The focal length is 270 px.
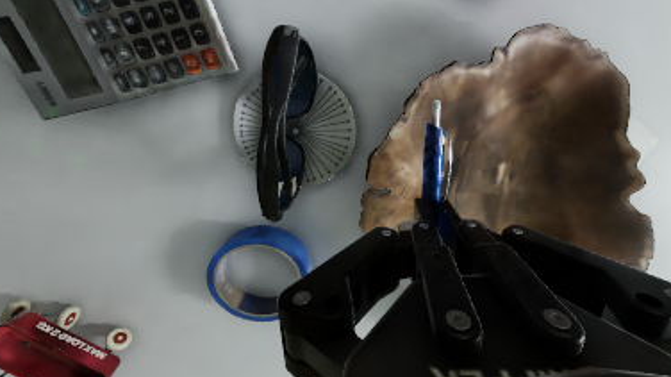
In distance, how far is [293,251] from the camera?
0.851 ft

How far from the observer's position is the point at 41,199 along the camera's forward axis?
0.283 m

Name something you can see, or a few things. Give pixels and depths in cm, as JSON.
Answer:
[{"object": "silver calculator", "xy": [74, 54], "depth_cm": 21.7}, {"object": "blue tape roll", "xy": [250, 309], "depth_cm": 28.9}, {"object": "pen", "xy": [434, 190], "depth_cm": 14.6}, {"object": "red toy wagon", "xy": [22, 347], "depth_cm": 30.7}, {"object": "dark glasses", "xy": [298, 83], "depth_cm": 21.4}, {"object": "round disc", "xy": [331, 149], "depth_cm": 23.9}]

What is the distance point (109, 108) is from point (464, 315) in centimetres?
30.1

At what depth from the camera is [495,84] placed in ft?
0.607

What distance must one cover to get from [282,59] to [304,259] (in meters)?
0.178

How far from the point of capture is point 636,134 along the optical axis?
218 mm

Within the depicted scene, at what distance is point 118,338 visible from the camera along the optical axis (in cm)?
31.8

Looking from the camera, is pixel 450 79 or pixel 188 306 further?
pixel 188 306

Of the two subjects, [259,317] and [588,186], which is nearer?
[588,186]

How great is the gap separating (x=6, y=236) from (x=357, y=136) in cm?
33.5

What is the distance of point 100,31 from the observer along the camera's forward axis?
0.698ft

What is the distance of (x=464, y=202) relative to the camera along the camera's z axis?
0.241 meters

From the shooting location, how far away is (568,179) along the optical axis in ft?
0.701

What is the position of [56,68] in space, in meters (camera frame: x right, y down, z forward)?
(-0.194, -0.088, 0.218)

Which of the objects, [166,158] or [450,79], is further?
[166,158]

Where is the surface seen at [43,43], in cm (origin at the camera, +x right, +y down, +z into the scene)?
(-19.8, -10.3, 21.3)

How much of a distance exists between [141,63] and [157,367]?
0.324 meters
